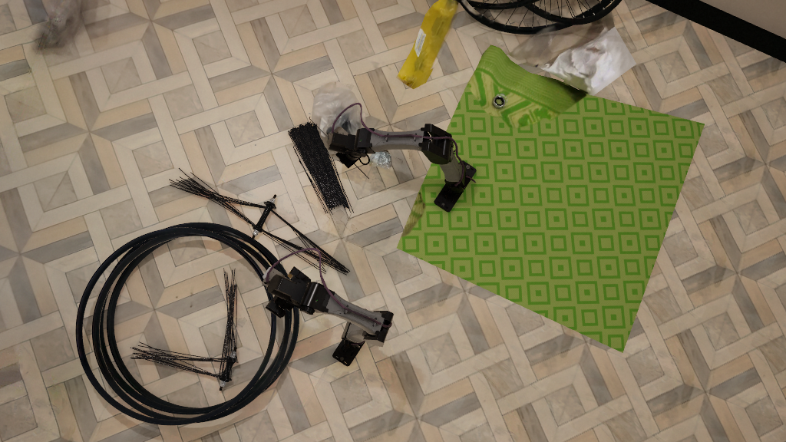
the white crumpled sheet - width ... 19cm.
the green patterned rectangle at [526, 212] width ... 76cm.
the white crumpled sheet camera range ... 306cm.
